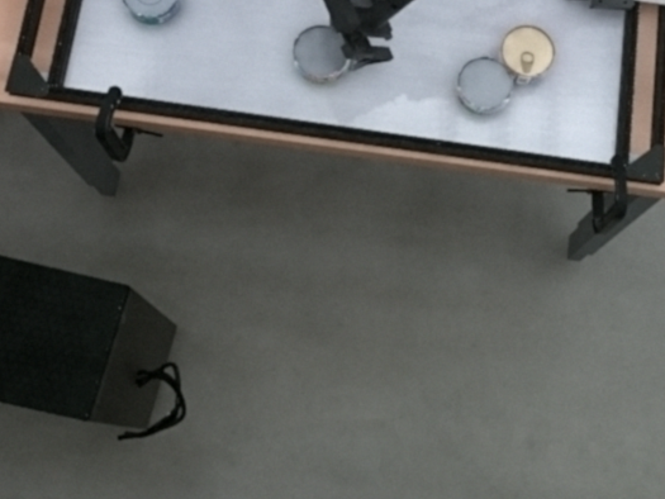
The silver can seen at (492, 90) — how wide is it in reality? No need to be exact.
0.1 meters
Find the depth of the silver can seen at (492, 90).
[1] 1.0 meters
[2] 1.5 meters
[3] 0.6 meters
2
